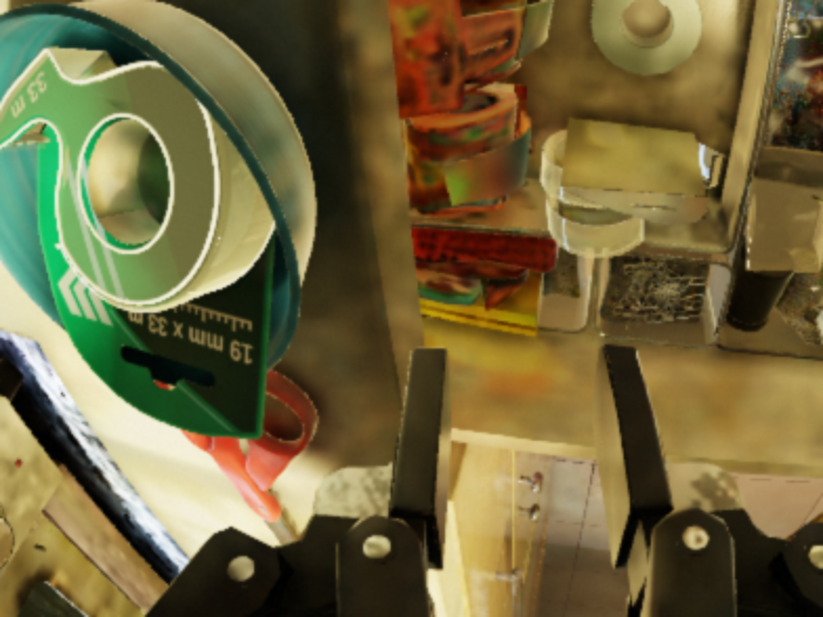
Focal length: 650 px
Does the extended centerline of the gripper come within 3.6 cm of pixel column 578, row 110?
Answer:
No.
From the wrist camera view, is the green packet on the gripper's left side?
Answer:
Yes.
Given the gripper's current pointing direction, how far ahead of the fingertips is the green packet (cm)? Number only.
Answer:
1.9
Which direction and how far sideways to align the fingertips with pixel column 786, row 380 (cm)?
Answer:
right: 17.1
How much more must the gripper move forward for its fingers to be level with pixel column 578, row 110 (cm)? Number only.
Answer:
25.3
What is the remaining forward travel for the fingers to reach pixel column 786, row 380 (cm)? Number only.
Answer:
16.2
